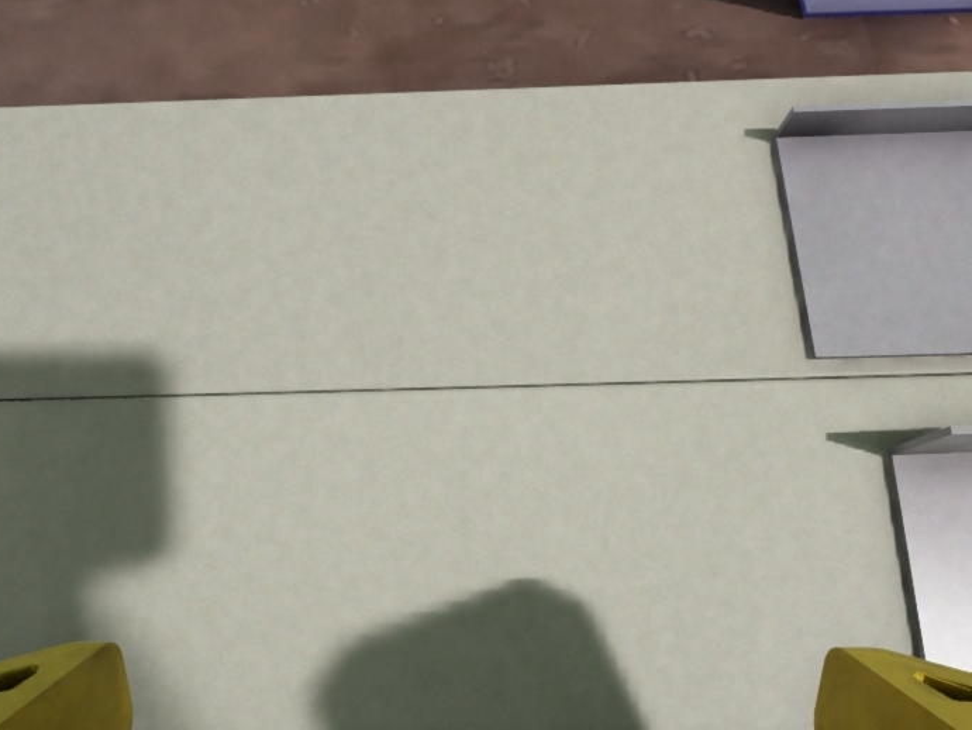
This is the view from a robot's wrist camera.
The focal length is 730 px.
The side offset from the fingertips to the cream profile at (609, 223) works out to 0.033 m to the right.
Your fingertips get to pixel (140, 372) if you move the hand 0.069 m to the left, 0.009 m up and 0.072 m forward.
The gap from the gripper tips to pixel (864, 492) is around 0.097 m.
The picture puts the cream profile at (609, 223) at a depth of 0.165 m.
